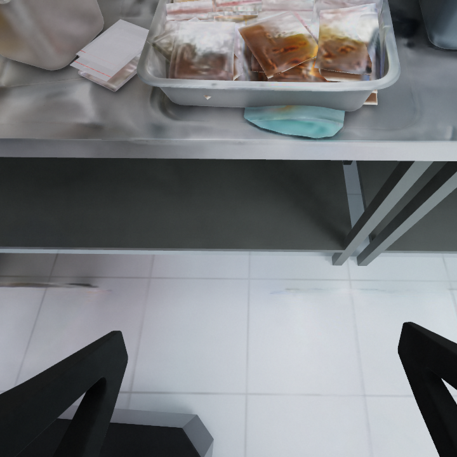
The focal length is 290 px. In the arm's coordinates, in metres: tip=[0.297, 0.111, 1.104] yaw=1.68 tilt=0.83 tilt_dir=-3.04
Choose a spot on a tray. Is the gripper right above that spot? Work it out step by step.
Tray: at (341, 99)
Going straight down, the gripper lands at: (257, 359)
Error right in the picture ~ 0.113 m
Error up in the picture ~ 0.290 m
Picture right, in the arm's axes = (cos(yaw), sin(yaw)) = (cos(1.68), sin(1.68)) = (-0.109, 0.994)
Picture up, in the arm's axes = (-sin(yaw), cos(yaw)) = (-0.994, -0.109)
Move = error right * picture right + error up * picture up = 0.113 * (-0.109, 0.994) + 0.290 * (-0.994, -0.109) = (-0.301, 0.081) m
New position = tip + move = (0.297, 0.111) + (-0.301, 0.081) = (-0.004, 0.192) m
Distance to move = sqrt((-0.301)**2 + 0.081**2) = 0.312 m
Lined up (within 0.02 m)? 0.312 >= 0.02, so no
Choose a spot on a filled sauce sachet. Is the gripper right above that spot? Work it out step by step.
Filled sauce sachet: at (344, 55)
Going straight down, the gripper lands at: (257, 359)
Error right in the picture ~ 0.110 m
Error up in the picture ~ 0.319 m
Picture right, in the arm's axes = (cos(yaw), sin(yaw)) = (cos(1.68), sin(1.68)) = (-0.109, 0.994)
Picture up, in the arm's axes = (-sin(yaw), cos(yaw)) = (-0.994, -0.109)
Move = error right * picture right + error up * picture up = 0.110 * (-0.109, 0.994) + 0.319 * (-0.994, -0.109) = (-0.329, 0.075) m
New position = tip + move = (0.297, 0.111) + (-0.329, 0.075) = (-0.032, 0.186) m
Distance to move = sqrt((-0.329)**2 + 0.075**2) = 0.337 m
Lined up (within 0.02 m)? 0.337 >= 0.02, so no
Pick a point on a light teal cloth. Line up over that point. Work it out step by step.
Light teal cloth: at (315, 117)
Going straight down, the gripper lands at: (257, 359)
Error right in the picture ~ 0.081 m
Error up in the picture ~ 0.279 m
Picture right, in the arm's axes = (cos(yaw), sin(yaw)) = (cos(1.68), sin(1.68)) = (-0.109, 0.994)
Picture up, in the arm's axes = (-sin(yaw), cos(yaw)) = (-0.994, -0.109)
Move = error right * picture right + error up * picture up = 0.081 * (-0.109, 0.994) + 0.279 * (-0.994, -0.109) = (-0.286, 0.050) m
New position = tip + move = (0.297, 0.111) + (-0.286, 0.050) = (0.011, 0.161) m
Distance to move = sqrt((-0.286)**2 + 0.050**2) = 0.290 m
Lined up already (within 0.02 m)? 0.290 >= 0.02, so no
